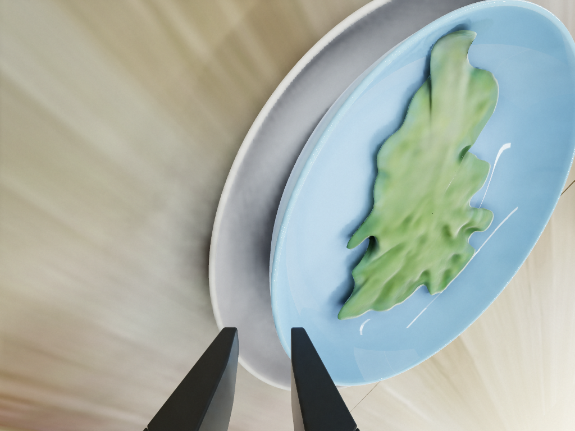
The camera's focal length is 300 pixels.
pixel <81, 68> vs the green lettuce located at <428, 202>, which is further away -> green lettuce located at <428, 202>
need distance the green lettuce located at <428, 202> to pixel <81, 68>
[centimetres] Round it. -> 16
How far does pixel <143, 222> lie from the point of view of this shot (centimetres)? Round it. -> 12
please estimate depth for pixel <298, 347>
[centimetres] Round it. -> 8
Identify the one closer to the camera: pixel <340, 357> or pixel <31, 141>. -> pixel <31, 141>
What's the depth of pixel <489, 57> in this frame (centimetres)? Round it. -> 14
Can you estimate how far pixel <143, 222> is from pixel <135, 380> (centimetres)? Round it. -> 9
